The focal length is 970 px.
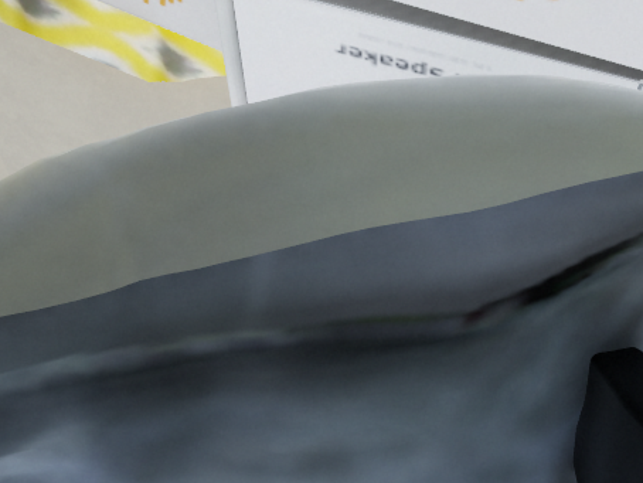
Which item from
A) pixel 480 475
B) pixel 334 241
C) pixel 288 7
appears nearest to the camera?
pixel 334 241

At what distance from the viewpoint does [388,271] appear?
0.066 meters

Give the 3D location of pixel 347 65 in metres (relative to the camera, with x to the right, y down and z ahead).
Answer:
(0.008, -0.052, 0.287)

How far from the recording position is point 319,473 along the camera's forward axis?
0.081 metres

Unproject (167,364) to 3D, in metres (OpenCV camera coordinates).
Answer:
(-0.011, 0.008, 0.067)

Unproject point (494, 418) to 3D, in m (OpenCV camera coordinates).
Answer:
(0.015, 0.015, 0.082)

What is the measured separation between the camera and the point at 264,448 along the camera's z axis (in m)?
0.079

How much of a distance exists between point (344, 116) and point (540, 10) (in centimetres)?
18.9

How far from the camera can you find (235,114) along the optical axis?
71mm

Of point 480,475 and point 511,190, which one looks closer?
point 511,190

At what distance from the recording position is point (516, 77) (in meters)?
0.076

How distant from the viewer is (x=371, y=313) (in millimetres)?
70

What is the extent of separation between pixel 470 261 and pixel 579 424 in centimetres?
2.9

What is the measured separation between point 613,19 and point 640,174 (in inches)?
7.29

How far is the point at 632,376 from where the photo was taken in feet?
0.260

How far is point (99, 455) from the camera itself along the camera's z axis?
2.89 inches

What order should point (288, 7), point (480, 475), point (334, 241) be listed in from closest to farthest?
point (334, 241) < point (480, 475) < point (288, 7)

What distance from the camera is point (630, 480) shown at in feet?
0.244

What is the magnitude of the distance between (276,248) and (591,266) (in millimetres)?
28

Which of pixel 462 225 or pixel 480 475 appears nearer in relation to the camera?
pixel 462 225
